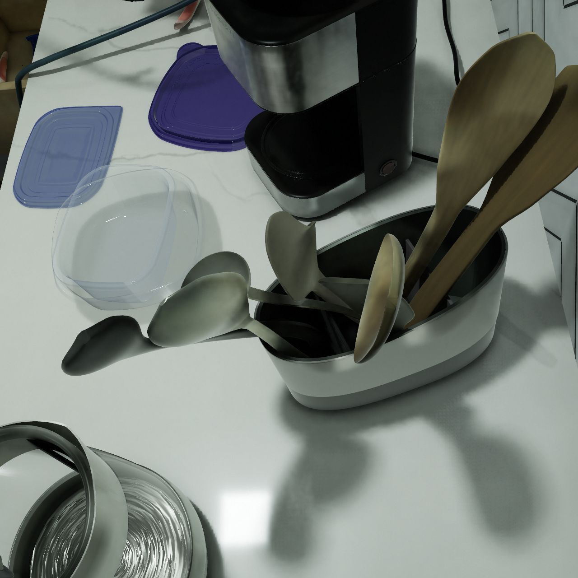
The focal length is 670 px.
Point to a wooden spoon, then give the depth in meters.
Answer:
(486, 95), 0.461 meters

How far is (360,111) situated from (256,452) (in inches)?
13.36

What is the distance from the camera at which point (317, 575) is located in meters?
0.573

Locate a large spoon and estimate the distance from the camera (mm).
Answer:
(202, 318), 399 mm

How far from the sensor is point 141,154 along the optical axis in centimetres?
83.4

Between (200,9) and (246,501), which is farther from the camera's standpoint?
(200,9)

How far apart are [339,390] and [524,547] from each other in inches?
7.91

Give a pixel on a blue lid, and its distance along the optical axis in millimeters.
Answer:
(64,154), 849 millimeters

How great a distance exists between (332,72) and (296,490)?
373 millimetres

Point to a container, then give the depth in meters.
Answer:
[95,259], 0.753 meters

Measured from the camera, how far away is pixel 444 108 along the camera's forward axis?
2.640 feet

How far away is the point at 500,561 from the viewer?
1.836ft

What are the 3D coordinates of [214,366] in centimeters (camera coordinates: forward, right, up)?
(68.1, -7.6, -7.9)

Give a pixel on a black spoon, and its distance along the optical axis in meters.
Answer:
(106, 336), 0.347 meters

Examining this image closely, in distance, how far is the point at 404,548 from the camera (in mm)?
574

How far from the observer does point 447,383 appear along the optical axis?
0.640m

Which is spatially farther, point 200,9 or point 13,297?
point 200,9

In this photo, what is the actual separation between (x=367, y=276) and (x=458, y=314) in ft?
0.380

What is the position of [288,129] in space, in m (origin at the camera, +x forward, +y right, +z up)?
(0.759, -0.001, 0.181)

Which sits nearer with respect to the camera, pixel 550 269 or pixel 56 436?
pixel 56 436

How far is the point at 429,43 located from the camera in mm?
861

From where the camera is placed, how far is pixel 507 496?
1.914ft
